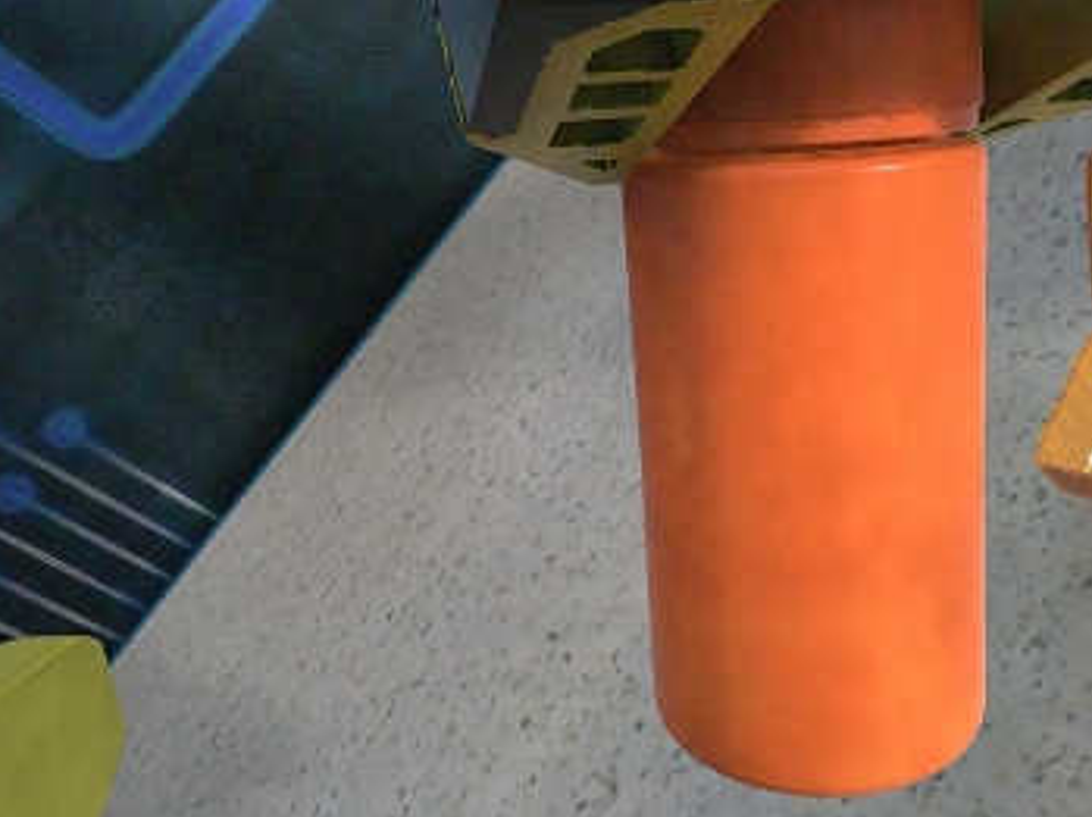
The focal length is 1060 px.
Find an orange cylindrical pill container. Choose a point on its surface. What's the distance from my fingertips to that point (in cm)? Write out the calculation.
Where the fingertips would meet: pixel (626, 686), depth ≈ 9.5 cm
Orange cylindrical pill container: pixel (821, 580), depth ≈ 13.9 cm
Forward = object depth − fingertip depth = 13.9 − 9.5 = 4.4 cm
Right of the fingertips ≈ 2.5 cm
Down from the fingertips ≈ 0.2 cm
Total distance = √(forward² + right² + down²) = √(4.4² + 2.5² + 0.2²) = 5.1 cm
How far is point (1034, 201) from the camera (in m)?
0.313
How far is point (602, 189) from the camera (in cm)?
49.3
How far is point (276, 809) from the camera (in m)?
0.367
